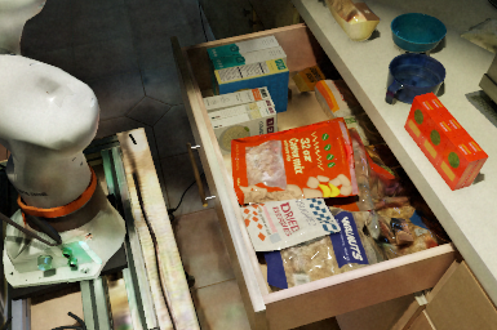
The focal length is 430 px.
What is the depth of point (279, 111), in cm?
115.7
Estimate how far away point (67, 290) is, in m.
0.807
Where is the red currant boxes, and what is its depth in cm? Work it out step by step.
Position in the image: (433, 126)
Edge pixels: (411, 106), (474, 178)
Span in the image = √((474 - 411)² + (178 - 106)²) = 96 px
Actual span ≈ 16.6 cm
Depth = focal length · actual span / span in the image = 430 · 16.6 / 96 = 74.4 cm
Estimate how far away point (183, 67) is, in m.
1.032
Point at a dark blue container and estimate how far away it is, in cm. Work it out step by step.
Position in the image: (400, 77)
Edge pixels: (387, 78), (444, 78)
Span in the image = 444 - 387 = 57 px
Actual span ≈ 11.2 cm
Depth = focal length · actual span / span in the image = 430 · 11.2 / 57 = 84.5 cm
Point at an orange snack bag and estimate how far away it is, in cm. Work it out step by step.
Position in the image: (325, 150)
Edge pixels: (232, 171), (353, 155)
Span in the image = √((353 - 232)² + (171 - 155)²) = 122 px
Actual span ≈ 26.2 cm
Depth = focal length · actual span / span in the image = 430 · 26.2 / 122 = 92.3 cm
